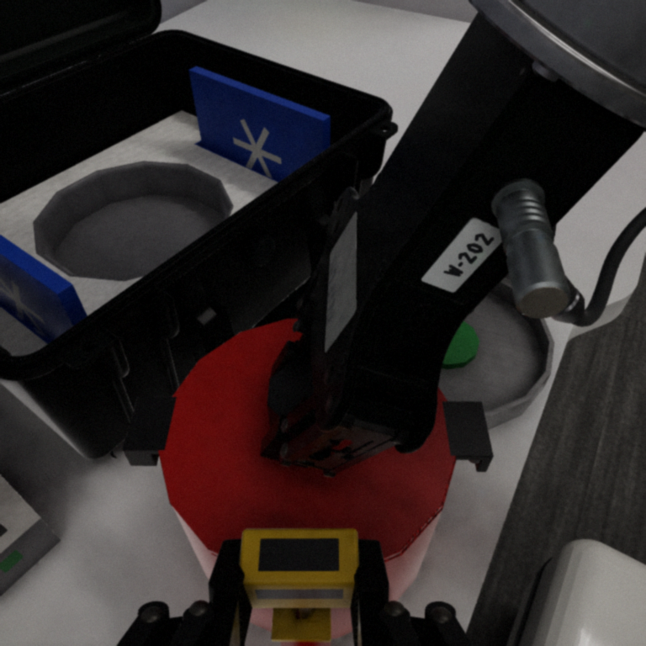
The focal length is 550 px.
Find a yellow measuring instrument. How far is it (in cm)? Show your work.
Pixel: (300, 574)
Edge pixels: (244, 573), (354, 573)
Span in the image = 354 - 244 = 110 px
True span ≈ 2.7 cm
Distance = focal length × true span / span in the image = 550 × 2.7 / 110 = 13.5 cm
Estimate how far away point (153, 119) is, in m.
0.454
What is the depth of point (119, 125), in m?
0.432
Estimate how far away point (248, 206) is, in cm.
27.9
